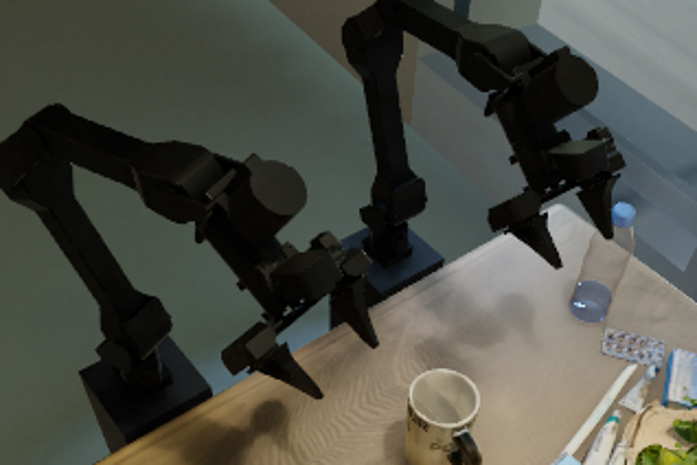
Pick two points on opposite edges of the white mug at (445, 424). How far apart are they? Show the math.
Actual size ≈ 9.0 cm
Endpoints: (405, 424), (473, 424)
Size in pixels = 473 − 405 = 68 px
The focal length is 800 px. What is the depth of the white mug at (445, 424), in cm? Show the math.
Depth = focal length × actual size / size in pixels = 800 × 9.0 / 68 = 105.9 cm
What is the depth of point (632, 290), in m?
1.345
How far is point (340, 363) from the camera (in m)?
1.212
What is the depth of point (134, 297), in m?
1.042
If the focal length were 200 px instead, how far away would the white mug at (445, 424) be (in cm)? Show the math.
Depth = focal length × actual size / size in pixels = 200 × 9.0 / 68 = 26.5 cm
